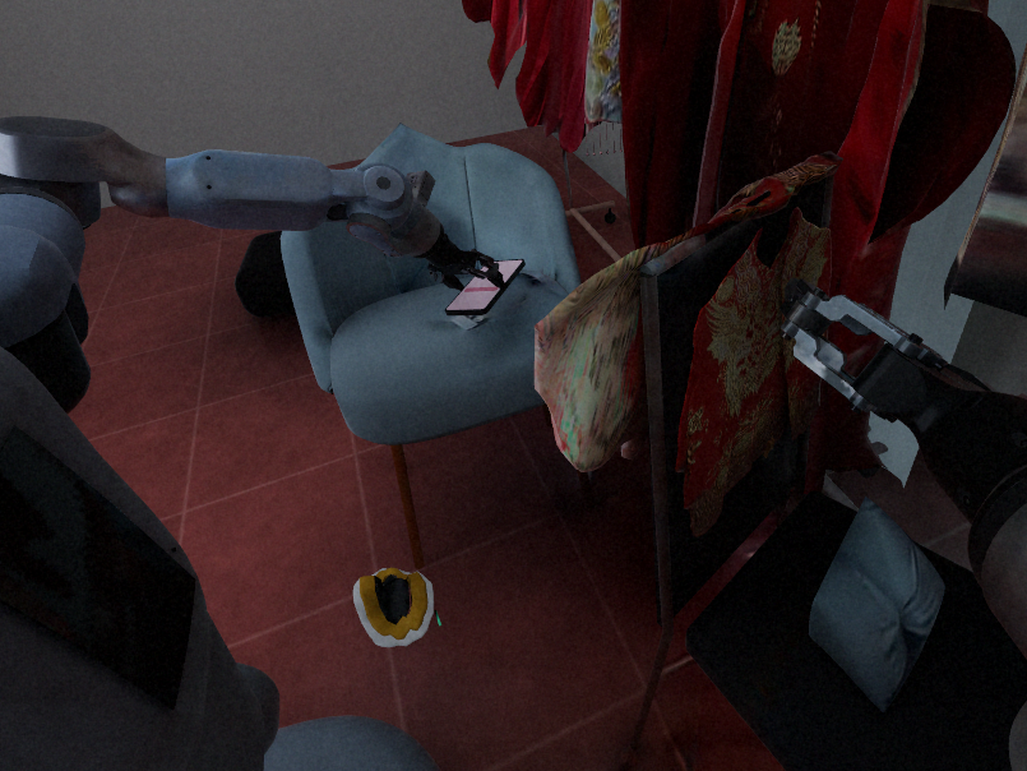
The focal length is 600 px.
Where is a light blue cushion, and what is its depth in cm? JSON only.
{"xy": [859, 626], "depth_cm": 61.3}
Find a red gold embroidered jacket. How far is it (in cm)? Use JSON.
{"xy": [721, 406], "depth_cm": 58.5}
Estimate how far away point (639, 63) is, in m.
0.923
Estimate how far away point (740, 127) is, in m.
0.817
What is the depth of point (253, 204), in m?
0.729
